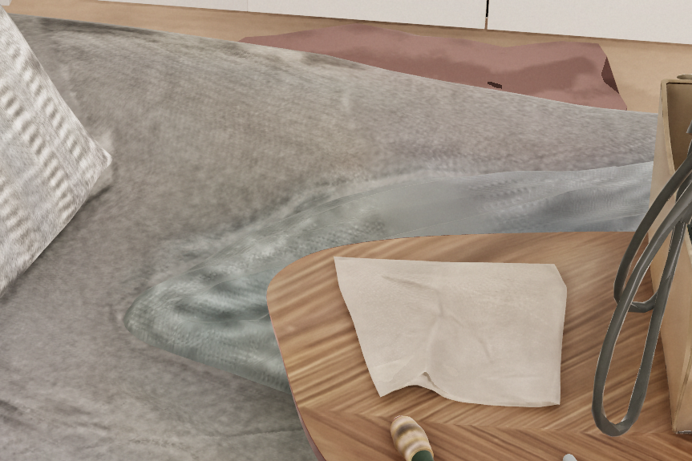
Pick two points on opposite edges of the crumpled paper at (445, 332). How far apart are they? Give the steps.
Actual size: about 12.3 cm
Edge pixels: (355, 329), (562, 336)
Apparent size = sqrt((562 - 355)^2 + (336 - 329)^2) = 207 px
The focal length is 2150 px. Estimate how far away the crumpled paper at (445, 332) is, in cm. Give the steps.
Depth = focal length * actual size / apparent size = 2150 * 12.3 / 207 = 127.8 cm
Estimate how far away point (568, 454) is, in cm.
117.9
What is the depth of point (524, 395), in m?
1.232
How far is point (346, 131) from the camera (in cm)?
229.7
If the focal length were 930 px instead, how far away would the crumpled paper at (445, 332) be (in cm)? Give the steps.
Depth = focal length * actual size / apparent size = 930 * 12.3 / 207 = 55.3 cm
